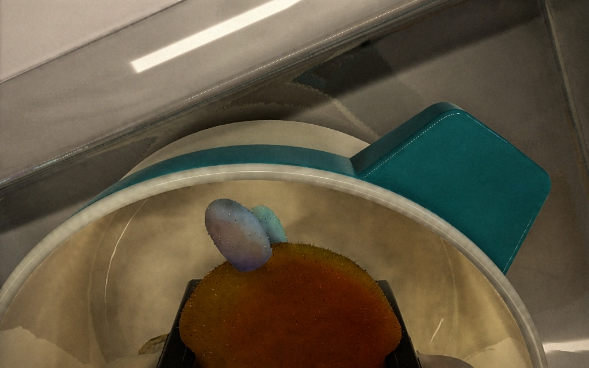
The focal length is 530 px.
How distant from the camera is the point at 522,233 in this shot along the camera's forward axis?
4.00 inches

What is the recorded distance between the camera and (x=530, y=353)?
107mm

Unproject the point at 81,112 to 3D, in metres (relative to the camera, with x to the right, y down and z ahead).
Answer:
(-0.034, -0.011, 0.085)

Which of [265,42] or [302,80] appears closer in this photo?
[265,42]

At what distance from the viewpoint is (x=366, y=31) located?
0.269 ft

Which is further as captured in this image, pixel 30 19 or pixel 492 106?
pixel 492 106

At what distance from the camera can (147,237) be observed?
0.528 feet

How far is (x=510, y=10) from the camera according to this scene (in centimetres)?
14.4

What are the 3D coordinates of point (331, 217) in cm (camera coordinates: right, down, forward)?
(1.1, 1.0, 15.8)

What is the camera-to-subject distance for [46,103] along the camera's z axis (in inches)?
3.34

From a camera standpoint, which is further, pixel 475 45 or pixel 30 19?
pixel 475 45

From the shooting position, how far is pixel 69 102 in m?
0.085

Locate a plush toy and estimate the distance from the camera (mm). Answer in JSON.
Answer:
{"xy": [229, 316], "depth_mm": 99}

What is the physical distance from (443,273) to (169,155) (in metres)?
0.090

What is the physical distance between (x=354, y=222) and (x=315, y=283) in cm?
6.0

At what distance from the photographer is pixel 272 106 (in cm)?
15.5

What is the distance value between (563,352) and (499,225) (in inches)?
4.12

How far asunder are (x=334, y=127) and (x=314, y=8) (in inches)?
3.09
